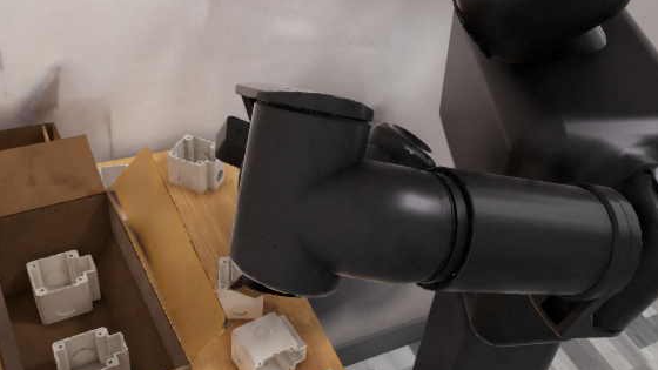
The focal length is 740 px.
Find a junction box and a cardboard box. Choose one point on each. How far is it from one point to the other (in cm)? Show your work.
Junction box: at (67, 274), depth ≈ 90.2 cm
Cardboard box: at (33, 203), depth ≈ 83.3 cm
Offset across the image ≈ 8.9 cm
Depth offset = 90.2 - 83.3 = 6.9 cm
Straight-line distance = √(offset across the image² + depth offset²) = √(8.9² + 6.9²) = 11.3 cm
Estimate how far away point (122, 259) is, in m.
0.89
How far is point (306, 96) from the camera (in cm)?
44.0
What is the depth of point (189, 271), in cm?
76.8
